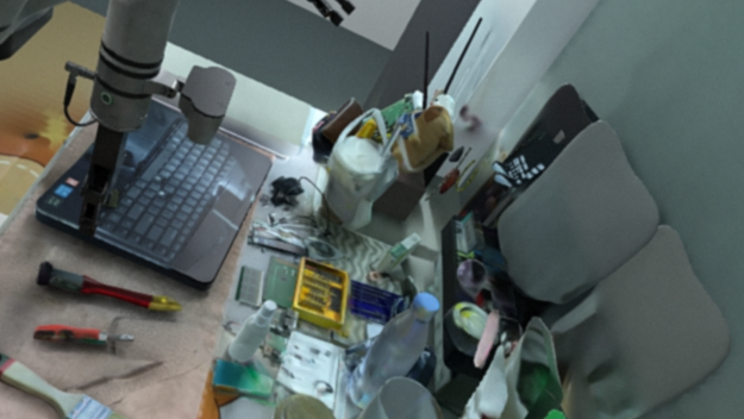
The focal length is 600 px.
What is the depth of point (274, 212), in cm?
98.9
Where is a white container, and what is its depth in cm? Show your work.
Location: (347, 206)
Opposite edges: (332, 152), (389, 185)
Size in pixels = √((389 − 332)² + (185 − 152)²) = 66 px
Real size ≈ 10.7 cm
Distance = focal length × real size / size in pixels = 600 × 10.7 / 66 = 97.3 cm
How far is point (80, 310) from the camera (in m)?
0.724
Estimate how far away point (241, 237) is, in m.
0.920
